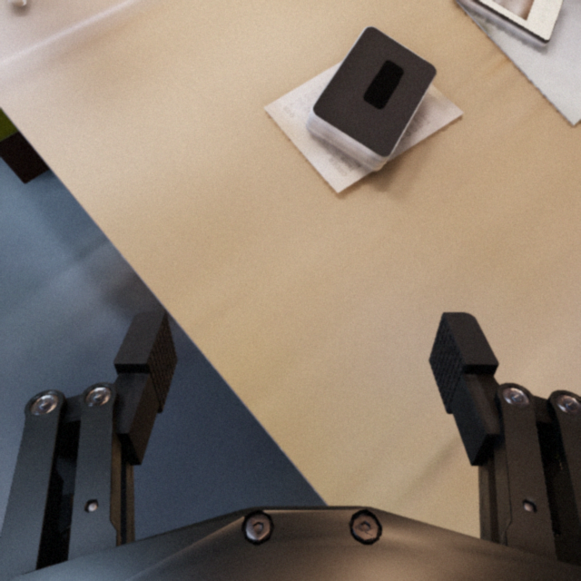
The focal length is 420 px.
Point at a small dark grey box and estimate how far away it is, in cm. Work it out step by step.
Pixel: (384, 75)
Endpoints: (333, 73), (409, 123)
Size in pixels = √((409 − 333)² + (123 − 73)²) = 91 px
True size ≈ 5.9 cm
Distance = focal length × true size / size in pixels = 420 × 5.9 / 91 = 27.2 cm
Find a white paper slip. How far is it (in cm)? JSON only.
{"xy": [331, 165], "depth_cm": 27.5}
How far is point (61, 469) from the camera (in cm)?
8.9
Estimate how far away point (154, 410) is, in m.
0.10
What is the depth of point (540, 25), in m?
0.33
